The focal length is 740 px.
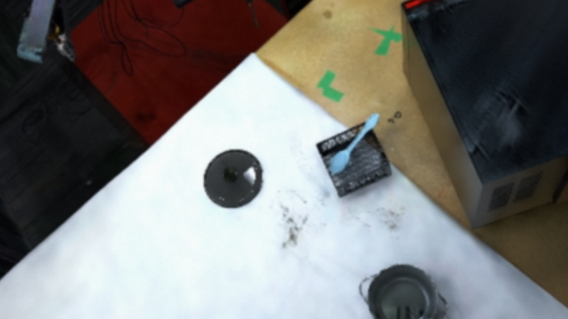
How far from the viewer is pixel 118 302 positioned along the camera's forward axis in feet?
4.731

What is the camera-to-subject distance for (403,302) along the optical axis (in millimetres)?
1344

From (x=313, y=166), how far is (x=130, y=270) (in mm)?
418

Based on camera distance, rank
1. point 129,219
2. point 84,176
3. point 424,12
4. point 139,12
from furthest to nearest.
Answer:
point 139,12, point 84,176, point 129,219, point 424,12

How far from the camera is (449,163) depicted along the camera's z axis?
4.326 ft

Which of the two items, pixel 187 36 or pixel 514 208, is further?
pixel 187 36

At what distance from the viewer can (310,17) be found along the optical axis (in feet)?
5.168

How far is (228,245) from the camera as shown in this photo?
1.440 meters

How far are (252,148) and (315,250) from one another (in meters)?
0.249

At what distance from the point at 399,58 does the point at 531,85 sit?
0.410 meters

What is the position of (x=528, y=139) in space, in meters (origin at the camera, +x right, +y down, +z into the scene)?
(0.364, -0.029, 1.106)

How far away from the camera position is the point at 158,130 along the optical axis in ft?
7.780

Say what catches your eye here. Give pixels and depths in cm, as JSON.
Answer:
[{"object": "black wire mesh basket", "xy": [340, 191], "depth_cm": 139.5}, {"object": "black pot lid", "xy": [233, 167], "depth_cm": 145.4}, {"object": "light blue spoon", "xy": [343, 160], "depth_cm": 143.4}, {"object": "silver metal pot", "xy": [409, 299], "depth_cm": 134.3}]

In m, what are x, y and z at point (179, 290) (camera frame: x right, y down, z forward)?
(-0.203, 0.254, 1.428)

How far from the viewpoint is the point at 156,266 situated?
57.17 inches

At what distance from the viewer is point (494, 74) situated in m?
1.150

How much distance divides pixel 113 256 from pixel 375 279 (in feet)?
1.739

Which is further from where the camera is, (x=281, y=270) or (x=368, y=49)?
(x=368, y=49)
